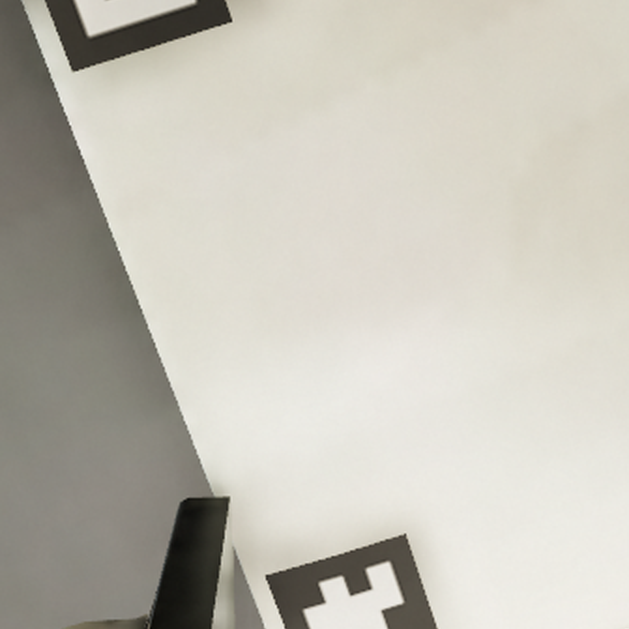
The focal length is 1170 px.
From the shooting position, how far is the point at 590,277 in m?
0.144

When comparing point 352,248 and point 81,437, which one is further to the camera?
point 81,437

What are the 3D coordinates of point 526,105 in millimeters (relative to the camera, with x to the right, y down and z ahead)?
(25, -25, 138)

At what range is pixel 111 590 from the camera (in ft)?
0.683

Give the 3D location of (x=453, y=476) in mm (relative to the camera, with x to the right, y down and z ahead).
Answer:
(18, 21, 152)

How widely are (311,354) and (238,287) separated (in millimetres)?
12

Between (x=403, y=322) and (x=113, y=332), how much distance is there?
6.6 centimetres

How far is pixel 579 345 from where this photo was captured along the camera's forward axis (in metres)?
0.147

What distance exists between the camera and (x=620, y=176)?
14.1cm

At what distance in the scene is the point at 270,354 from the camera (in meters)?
0.147

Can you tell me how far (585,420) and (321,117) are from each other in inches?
2.03

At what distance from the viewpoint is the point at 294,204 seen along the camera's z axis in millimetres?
142

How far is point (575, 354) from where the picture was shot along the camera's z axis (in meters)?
0.147

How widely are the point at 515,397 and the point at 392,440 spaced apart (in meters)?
0.017

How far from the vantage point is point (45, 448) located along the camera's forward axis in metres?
0.200

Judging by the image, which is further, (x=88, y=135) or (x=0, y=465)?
(x=0, y=465)

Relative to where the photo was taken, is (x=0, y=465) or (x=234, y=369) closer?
(x=234, y=369)
